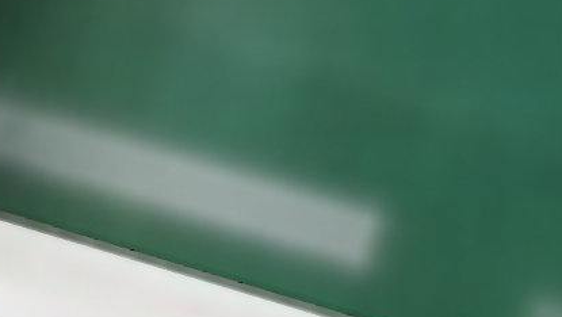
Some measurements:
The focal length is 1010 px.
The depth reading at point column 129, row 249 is 8.6 inches.
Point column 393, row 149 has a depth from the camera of 8.5 inches.
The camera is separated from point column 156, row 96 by 8.4 inches.
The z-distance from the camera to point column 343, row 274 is 8.6 inches.
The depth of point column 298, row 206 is 8.6 inches.
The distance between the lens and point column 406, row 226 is 8.6 inches.
